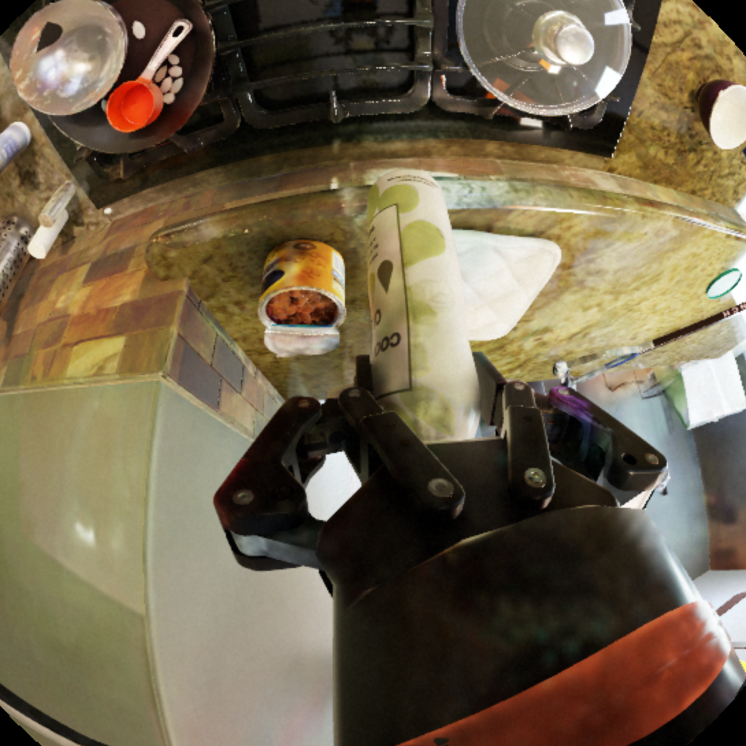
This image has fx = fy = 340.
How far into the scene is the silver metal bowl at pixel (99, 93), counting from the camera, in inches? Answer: 7 in
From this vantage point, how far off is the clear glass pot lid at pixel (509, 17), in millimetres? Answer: 157 mm
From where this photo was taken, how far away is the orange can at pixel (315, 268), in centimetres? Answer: 29 cm
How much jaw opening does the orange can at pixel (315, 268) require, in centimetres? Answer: 8 cm
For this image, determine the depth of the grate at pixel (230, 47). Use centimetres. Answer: 20 cm
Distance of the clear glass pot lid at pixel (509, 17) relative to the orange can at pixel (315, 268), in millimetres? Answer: 301 mm
